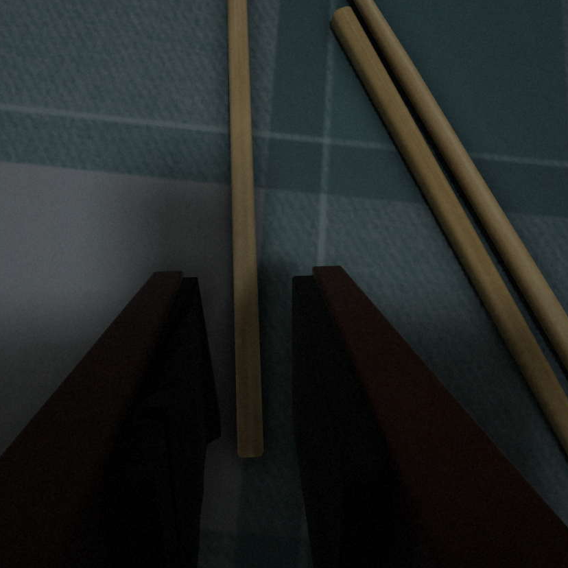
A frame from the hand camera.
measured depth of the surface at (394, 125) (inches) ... 3.9
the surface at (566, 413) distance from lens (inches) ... 3.6
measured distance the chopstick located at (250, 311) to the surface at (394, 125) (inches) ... 2.1
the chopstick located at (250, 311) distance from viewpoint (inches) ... 3.5
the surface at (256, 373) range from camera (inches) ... 3.5
